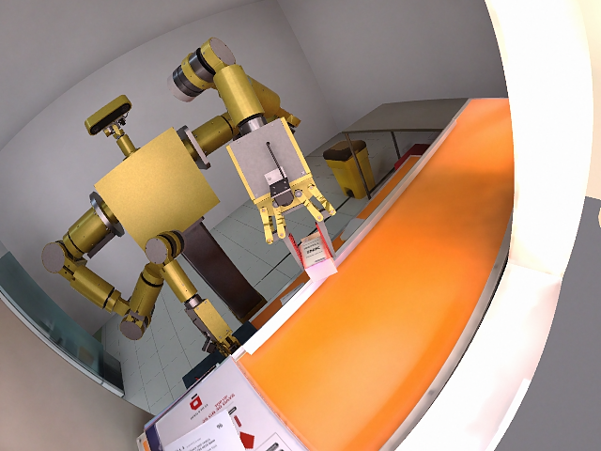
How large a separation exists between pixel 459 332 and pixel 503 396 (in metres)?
0.12

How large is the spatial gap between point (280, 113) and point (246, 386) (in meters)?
0.54

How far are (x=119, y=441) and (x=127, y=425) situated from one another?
6.7cm

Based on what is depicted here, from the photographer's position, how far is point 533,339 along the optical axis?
190 millimetres

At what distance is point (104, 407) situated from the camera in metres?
0.33

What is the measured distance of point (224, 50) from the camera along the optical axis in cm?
34.0

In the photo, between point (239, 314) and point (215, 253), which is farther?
point (239, 314)

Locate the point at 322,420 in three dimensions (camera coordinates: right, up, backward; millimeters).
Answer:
(28, -245, -271)

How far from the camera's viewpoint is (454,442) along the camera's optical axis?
16.1 cm

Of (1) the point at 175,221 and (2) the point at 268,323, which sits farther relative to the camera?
(1) the point at 175,221

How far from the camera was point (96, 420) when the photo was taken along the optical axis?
28.0cm

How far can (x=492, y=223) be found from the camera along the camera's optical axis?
1.265 ft

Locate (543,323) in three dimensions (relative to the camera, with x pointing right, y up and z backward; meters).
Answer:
(0.274, -0.111, -0.195)

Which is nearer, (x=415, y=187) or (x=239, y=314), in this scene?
(x=415, y=187)

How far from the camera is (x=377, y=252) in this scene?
47.3 centimetres

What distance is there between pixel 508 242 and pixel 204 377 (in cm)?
56.5

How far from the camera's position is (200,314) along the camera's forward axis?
1.646 feet
